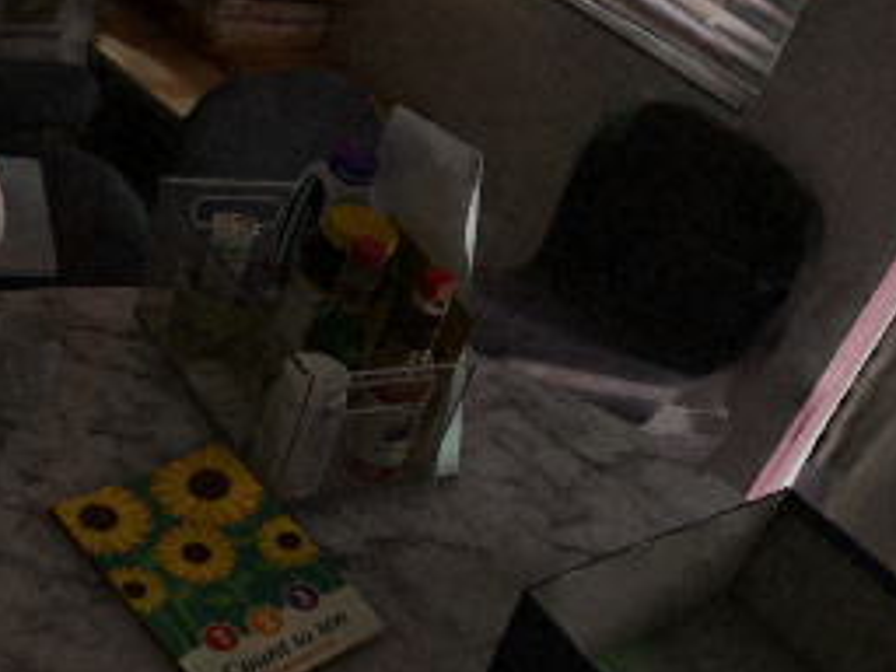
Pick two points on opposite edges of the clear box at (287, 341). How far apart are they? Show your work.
Physical size ≈ 28.8 cm
Opposite edges: (154, 216), (426, 472)
Size in pixels = sqrt((426 - 154)^2 + (472 - 216)^2) = 374 px
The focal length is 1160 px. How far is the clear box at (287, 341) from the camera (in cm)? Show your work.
Depth = focal length * physical size / size in pixels = 1160 * 28.8 / 374 = 89.3 cm
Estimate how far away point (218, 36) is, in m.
2.153
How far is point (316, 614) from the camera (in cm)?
75.4
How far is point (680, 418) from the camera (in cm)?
171.6
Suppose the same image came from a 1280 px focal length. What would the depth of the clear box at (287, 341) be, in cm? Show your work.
Depth = focal length * physical size / size in pixels = 1280 * 28.8 / 374 = 98.6 cm
